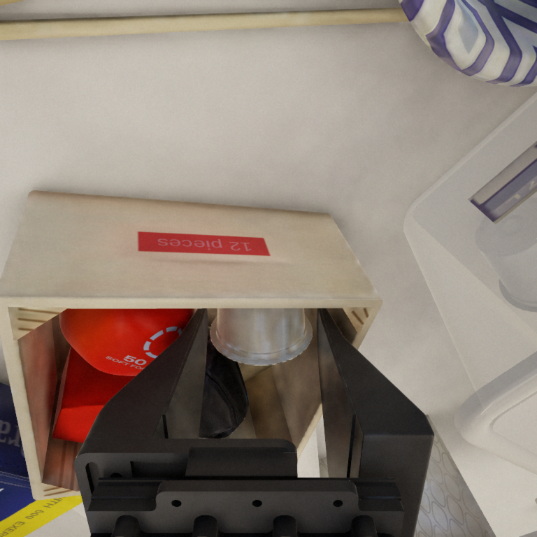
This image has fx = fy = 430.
Operator: In the direction the gripper is pointing, how far off is the spot at (466, 527)?
Robot: 4.1 cm
Operator: What's the approach distance from the fingertips to the spot at (282, 417)?
Robot: 2.2 cm
Operator: With depth held fixed, what translation aligns the gripper with the spot at (282, 417)?
Robot: right 1.1 cm, down 8.0 cm
Operator: Looking at this frame, how far are the fingertips from the spot at (227, 212)?
Robot: 4.8 cm
Operator: As viewed from the wrist camera, by how much is the spot at (466, 527) above or below the gripper's line?
Robot: down 20.0 cm
